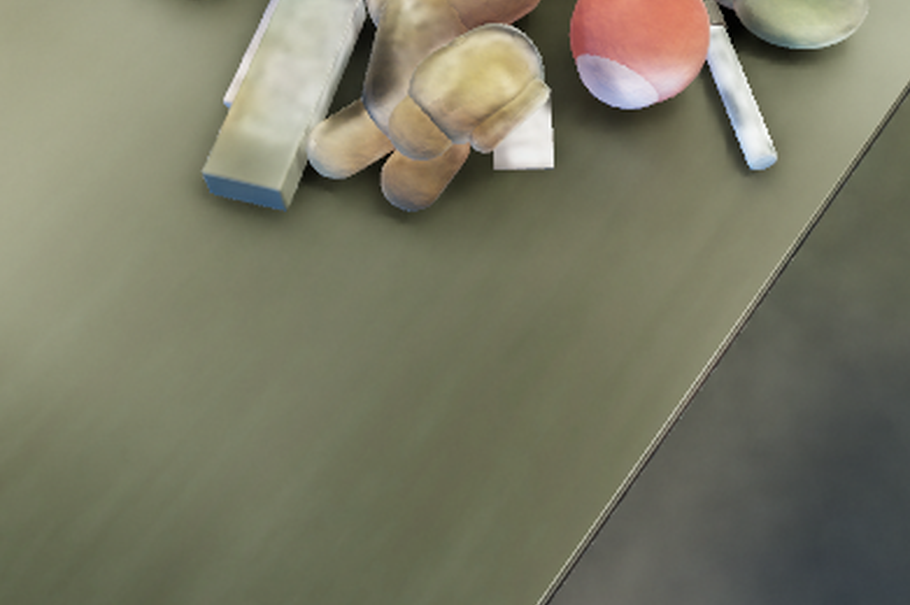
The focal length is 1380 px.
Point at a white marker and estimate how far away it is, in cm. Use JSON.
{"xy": [745, 126], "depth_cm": 72.2}
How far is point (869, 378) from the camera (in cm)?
146.3
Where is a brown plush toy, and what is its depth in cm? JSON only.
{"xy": [468, 75], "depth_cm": 66.7}
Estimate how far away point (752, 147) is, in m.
0.72
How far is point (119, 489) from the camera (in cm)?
63.9
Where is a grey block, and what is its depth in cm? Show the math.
Position in the image: (313, 70)
Edges: (244, 75), (328, 109)
Size in pixels = √((328 - 244)² + (109 - 75)²) = 91 px
Physical size ≈ 4.6 cm
Depth = focal length · physical size / size in pixels = 1380 · 4.6 / 91 = 69.8 cm
